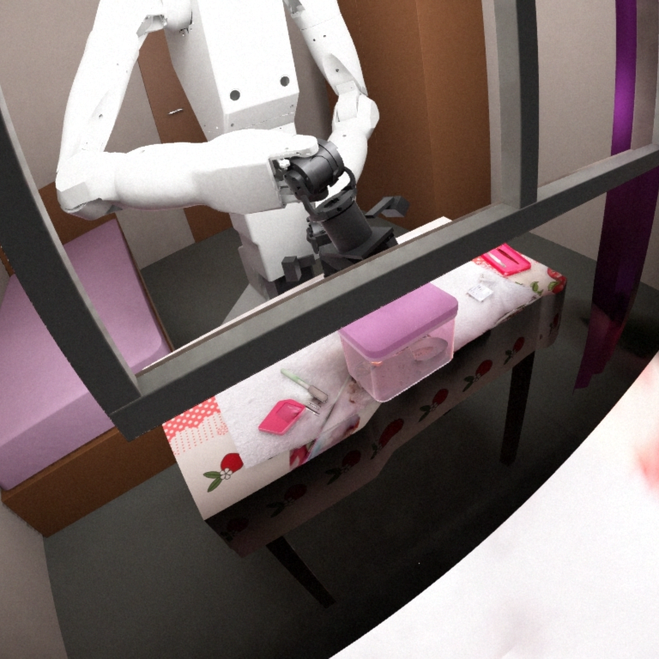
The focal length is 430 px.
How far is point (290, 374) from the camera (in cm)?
73.9
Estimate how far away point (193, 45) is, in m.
0.752
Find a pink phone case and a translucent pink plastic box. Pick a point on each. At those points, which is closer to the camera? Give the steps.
Pink phone case: pixel (511, 266), depth ~ 93.1 cm
Translucent pink plastic box: pixel (438, 352), depth ~ 68.8 cm
Compare the depths: 68.8 < 93.1
Closer: translucent pink plastic box
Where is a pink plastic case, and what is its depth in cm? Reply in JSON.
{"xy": [281, 414], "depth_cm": 67.9}
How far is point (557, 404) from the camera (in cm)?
150.4
